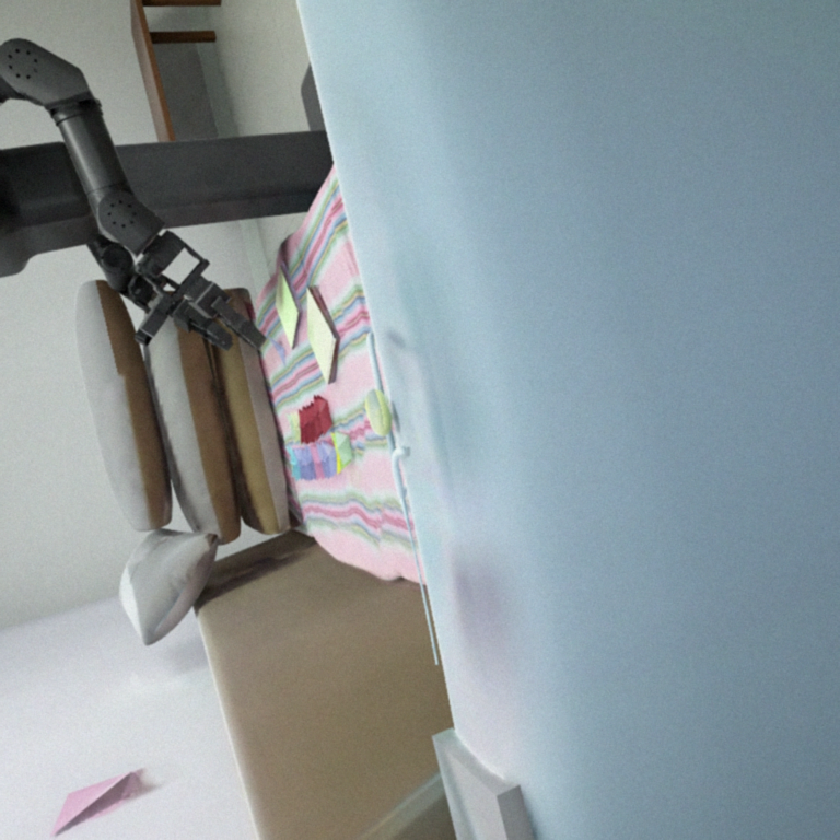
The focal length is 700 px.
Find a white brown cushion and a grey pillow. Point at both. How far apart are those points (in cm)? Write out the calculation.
White brown cushion: at (125, 389), depth ≈ 187.4 cm
Grey pillow: at (166, 585), depth ≈ 174.3 cm
Offset in the image plane ≈ 51.9 cm
Depth offset = 187.4 − 174.3 = 13.1 cm
Distance = √(offset in the image plane² + depth offset²) = √(51.9² + 13.1²) = 53.5 cm
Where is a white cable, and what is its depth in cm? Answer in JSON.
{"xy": [403, 493], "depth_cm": 54.2}
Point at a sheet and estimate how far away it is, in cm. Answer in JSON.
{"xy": [282, 300], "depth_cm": 160.6}
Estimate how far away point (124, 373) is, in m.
1.879
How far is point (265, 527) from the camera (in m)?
2.005
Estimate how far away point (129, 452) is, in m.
1.860
